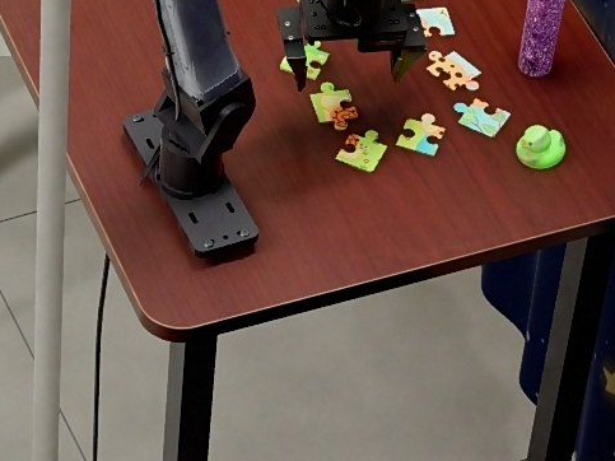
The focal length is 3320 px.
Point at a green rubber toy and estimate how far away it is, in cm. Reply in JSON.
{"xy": [546, 145], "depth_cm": 339.4}
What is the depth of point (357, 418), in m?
4.125
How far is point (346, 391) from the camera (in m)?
4.154
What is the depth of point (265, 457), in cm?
407.3
